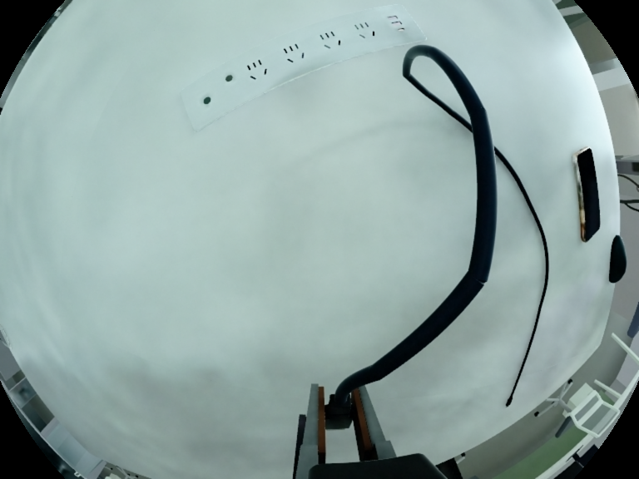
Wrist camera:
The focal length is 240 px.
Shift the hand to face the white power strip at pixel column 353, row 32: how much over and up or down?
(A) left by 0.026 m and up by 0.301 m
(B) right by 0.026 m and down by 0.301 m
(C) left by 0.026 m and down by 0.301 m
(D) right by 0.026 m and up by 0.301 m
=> D
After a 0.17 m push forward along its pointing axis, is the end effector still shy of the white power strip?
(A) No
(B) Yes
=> A
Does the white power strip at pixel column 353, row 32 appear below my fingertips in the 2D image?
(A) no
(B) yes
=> A
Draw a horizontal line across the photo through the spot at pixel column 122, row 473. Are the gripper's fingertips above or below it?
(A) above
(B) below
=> A
